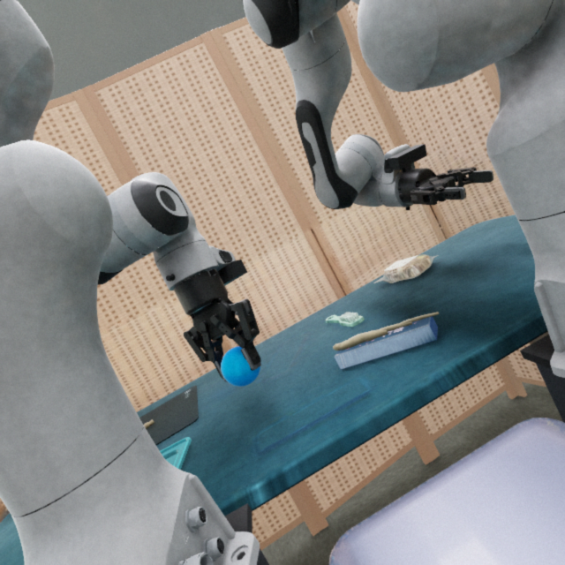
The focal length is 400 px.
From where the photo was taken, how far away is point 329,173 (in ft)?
2.673

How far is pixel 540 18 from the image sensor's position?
0.312m

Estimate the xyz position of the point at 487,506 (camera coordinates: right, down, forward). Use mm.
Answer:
(124, 135, 239)

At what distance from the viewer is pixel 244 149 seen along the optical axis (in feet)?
4.457

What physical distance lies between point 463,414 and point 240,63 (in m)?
1.523

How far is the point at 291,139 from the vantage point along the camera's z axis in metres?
1.387

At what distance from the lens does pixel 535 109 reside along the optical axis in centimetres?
31.8

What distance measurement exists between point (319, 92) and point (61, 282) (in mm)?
595

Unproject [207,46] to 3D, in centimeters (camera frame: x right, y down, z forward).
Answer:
(-25.1, -79.4, 132.9)

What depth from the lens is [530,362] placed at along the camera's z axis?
1.448 meters

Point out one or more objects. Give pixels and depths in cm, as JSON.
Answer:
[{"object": "long beige stick", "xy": [357, 342], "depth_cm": 63.6}, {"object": "blue ball", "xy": [240, 372], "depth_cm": 60.3}, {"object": "clear plastic package", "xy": [398, 269], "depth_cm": 100.7}, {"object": "blue patterned box", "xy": [429, 326], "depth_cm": 56.8}]

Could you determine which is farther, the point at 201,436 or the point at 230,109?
the point at 230,109

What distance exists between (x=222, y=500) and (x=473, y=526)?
30.5 cm

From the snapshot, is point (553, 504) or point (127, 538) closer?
point (553, 504)

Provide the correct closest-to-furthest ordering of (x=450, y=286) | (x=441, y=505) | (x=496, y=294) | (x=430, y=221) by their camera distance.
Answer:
(x=441, y=505), (x=496, y=294), (x=450, y=286), (x=430, y=221)

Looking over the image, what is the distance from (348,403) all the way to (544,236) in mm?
304

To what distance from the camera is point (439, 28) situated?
280 mm

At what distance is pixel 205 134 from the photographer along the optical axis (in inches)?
52.73
